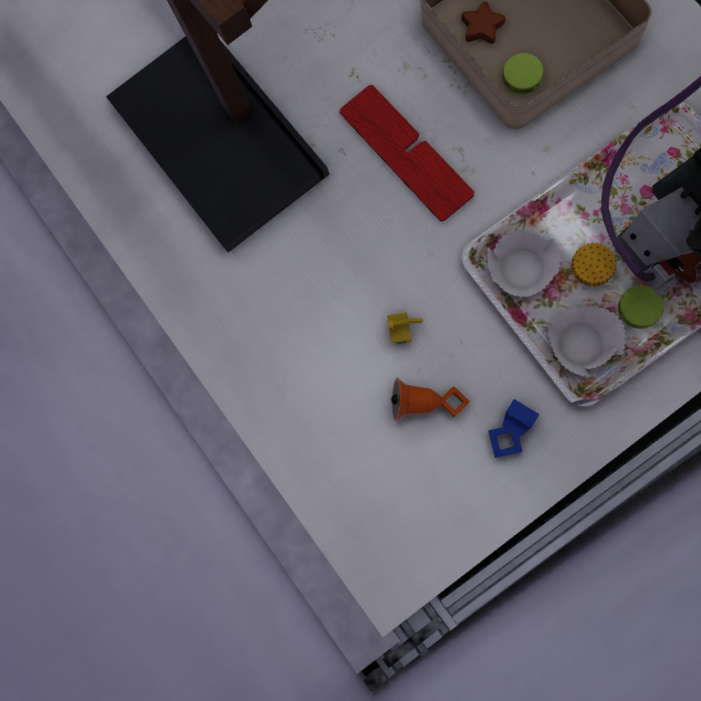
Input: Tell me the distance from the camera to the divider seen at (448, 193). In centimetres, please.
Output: 94.7
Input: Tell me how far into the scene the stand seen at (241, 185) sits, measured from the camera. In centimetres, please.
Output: 95.9
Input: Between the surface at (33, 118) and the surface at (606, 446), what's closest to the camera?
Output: surface at (606, 446)
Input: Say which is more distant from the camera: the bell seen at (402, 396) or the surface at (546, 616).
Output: bell seen at (402, 396)
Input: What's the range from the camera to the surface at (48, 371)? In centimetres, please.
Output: 48.5
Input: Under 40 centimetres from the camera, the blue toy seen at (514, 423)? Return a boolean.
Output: False
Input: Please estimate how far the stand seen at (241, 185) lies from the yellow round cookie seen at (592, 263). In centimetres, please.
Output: 39.3
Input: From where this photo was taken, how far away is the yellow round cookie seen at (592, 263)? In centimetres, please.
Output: 90.0
